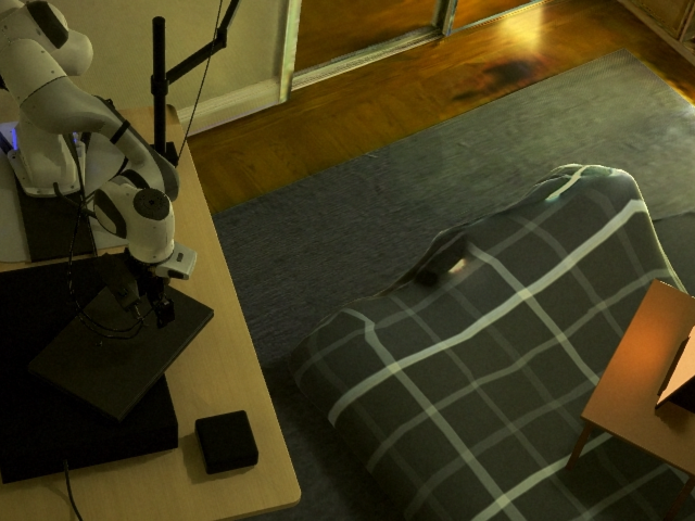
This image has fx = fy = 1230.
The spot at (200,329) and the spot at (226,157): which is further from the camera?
the spot at (226,157)
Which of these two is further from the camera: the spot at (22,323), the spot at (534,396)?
the spot at (534,396)
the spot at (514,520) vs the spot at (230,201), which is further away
the spot at (230,201)
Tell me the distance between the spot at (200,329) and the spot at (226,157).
1.83 m
